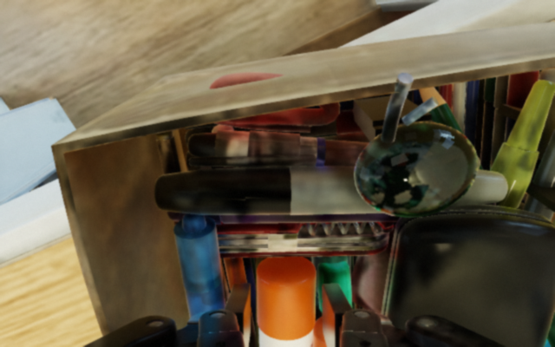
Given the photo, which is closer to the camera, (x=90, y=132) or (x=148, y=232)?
(x=90, y=132)

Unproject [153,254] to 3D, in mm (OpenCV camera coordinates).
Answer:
(-51, 33, 163)

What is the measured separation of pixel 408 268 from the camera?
0.148 metres

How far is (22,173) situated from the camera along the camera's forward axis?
754 mm

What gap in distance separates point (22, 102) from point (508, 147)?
42.22 inches

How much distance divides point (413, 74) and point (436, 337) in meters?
0.073

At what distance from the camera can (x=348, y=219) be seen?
161 millimetres

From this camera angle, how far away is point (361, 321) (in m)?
0.121

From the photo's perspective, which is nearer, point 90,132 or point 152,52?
point 90,132

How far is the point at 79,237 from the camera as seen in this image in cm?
11.3

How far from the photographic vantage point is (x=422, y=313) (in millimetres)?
152

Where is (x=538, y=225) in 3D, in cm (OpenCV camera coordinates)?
(9.2, 1.8, 14.1)

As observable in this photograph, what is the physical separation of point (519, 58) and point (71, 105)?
3.373 feet

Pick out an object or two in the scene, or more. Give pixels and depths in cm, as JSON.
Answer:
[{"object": "blue marker", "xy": [205, 293], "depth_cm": 15.9}, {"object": "big marker", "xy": [257, 186], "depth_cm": 14.3}]

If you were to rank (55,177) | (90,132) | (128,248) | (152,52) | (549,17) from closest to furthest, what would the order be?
1. (90,132)
2. (128,248)
3. (549,17)
4. (152,52)
5. (55,177)

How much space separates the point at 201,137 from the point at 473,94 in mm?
135

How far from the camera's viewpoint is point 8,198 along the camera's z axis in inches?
27.67

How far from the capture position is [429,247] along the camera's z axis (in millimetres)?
143
